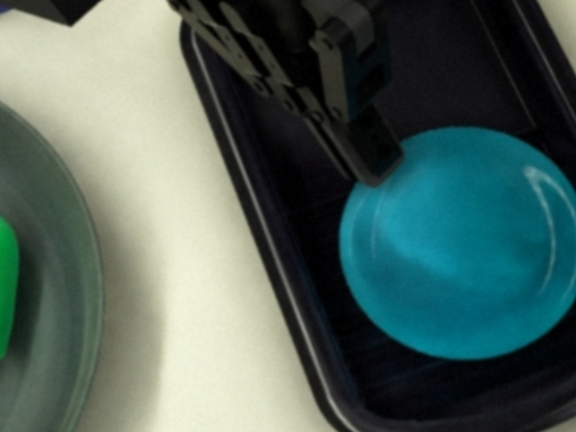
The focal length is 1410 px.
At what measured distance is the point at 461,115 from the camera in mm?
626

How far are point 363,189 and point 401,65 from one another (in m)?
0.09

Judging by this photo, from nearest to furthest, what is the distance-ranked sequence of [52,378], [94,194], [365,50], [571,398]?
[365,50] < [571,398] < [52,378] < [94,194]

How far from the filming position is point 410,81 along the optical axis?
25.05 inches

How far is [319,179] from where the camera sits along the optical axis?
620 mm

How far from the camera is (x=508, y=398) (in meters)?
0.55

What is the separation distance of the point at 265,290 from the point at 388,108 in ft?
0.33

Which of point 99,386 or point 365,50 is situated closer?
point 365,50

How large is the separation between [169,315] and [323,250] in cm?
7.1

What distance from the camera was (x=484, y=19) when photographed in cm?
64.6

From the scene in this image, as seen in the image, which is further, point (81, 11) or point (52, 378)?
point (52, 378)

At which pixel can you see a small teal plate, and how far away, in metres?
(489, 208), 0.576 metres

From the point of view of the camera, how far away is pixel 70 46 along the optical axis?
66.6cm

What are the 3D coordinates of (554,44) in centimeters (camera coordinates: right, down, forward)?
(11.5, -7.5, 60.6)

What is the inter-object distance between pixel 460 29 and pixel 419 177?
0.321 feet

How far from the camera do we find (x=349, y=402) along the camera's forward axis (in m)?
0.55

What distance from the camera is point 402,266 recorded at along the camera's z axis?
1.864 feet

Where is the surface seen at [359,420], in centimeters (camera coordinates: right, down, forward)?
(2.7, 7.9, 54.2)
